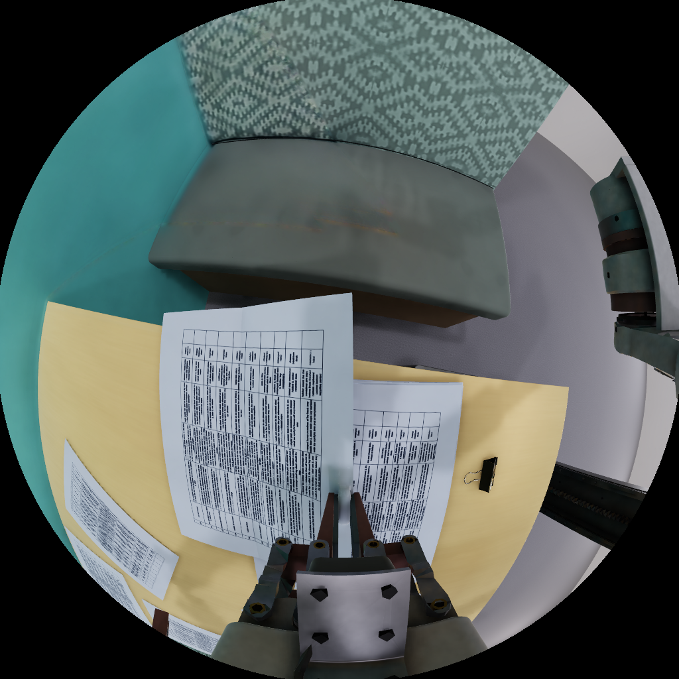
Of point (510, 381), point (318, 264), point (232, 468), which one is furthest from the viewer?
point (318, 264)

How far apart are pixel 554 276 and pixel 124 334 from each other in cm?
204.6

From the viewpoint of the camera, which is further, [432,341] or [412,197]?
[432,341]

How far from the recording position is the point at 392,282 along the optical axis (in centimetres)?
55.2

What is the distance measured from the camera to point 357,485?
0.201 m

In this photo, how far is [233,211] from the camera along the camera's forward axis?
548 millimetres

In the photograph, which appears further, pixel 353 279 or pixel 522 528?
pixel 353 279

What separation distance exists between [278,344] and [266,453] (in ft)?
0.324

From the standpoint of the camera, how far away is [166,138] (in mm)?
382

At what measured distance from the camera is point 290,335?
192mm

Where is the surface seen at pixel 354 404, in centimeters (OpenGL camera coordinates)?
(1.4, -5.9, -21.1)

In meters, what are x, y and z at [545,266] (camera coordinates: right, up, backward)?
(1.405, 0.496, -1.131)

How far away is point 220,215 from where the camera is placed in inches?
21.43

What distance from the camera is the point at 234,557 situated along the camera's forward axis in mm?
188

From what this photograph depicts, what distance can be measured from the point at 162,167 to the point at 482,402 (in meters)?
0.932

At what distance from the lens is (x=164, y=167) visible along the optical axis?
0.438m

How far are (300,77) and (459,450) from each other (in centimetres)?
91.1
